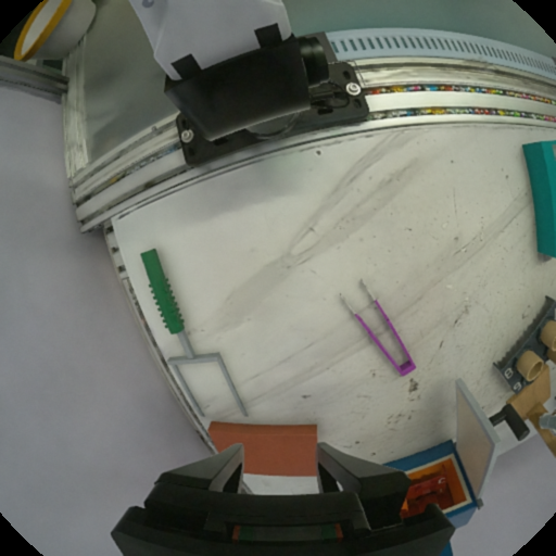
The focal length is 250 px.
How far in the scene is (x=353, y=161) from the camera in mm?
226

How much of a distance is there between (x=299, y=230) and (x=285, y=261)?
0.117ft

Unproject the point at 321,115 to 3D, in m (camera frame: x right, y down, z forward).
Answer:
(0.043, -0.160, 0.208)

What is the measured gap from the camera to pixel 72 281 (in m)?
0.262

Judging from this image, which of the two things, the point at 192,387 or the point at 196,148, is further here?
the point at 192,387

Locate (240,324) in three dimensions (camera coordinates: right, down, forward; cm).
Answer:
(-4.5, 5.5, 29.5)

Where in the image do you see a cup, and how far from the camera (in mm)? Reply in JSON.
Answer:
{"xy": [533, 363], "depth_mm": 199}

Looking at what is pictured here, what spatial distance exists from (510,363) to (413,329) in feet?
0.622

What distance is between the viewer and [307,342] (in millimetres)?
291

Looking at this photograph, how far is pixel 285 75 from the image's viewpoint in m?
0.094

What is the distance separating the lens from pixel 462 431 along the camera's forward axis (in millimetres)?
244

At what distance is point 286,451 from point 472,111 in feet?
1.759

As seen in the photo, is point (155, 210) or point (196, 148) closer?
point (196, 148)

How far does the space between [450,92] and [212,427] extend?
0.566 metres

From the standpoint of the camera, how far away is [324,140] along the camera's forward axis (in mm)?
224

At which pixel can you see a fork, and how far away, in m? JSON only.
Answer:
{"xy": [156, 281], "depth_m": 0.272}

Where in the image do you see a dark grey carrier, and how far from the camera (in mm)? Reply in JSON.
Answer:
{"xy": [529, 343], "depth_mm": 226}

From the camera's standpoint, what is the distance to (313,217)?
0.249 metres

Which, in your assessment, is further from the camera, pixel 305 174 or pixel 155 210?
pixel 155 210

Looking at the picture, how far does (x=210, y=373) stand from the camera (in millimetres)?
326

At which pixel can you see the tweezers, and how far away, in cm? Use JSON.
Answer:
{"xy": [405, 368], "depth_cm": 27.2}
